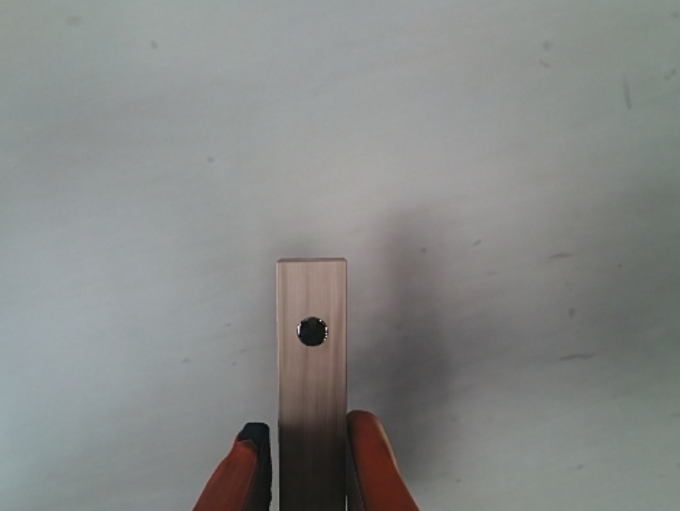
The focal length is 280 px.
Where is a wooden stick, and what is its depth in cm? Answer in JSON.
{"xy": [319, 491], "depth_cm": 7.2}
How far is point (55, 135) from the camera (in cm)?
10.3
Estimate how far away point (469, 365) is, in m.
0.112
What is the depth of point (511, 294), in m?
0.111
